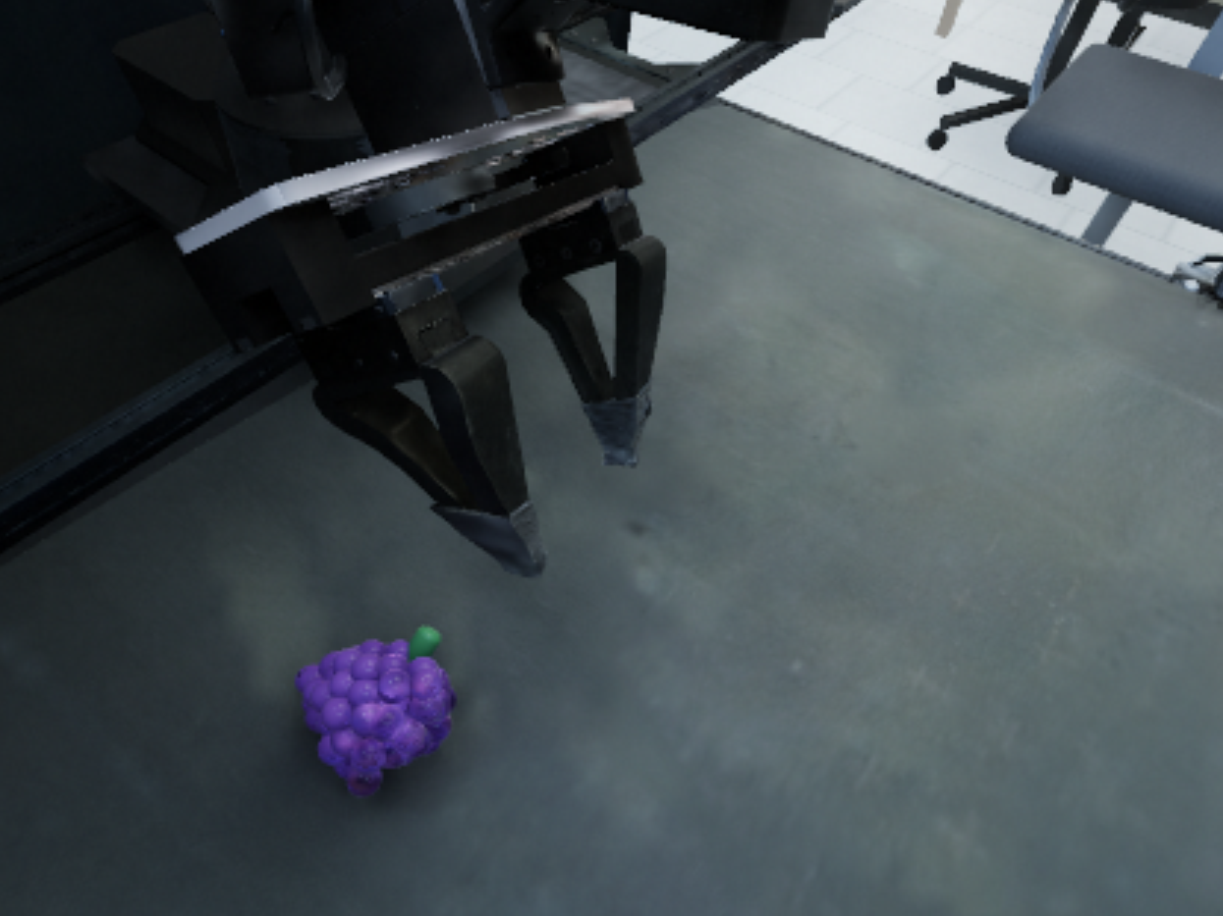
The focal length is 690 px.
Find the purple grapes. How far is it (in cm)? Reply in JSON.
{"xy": [381, 681], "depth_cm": 23.8}
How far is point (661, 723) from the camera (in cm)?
28.3
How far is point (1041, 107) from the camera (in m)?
1.276
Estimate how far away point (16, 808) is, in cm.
25.6
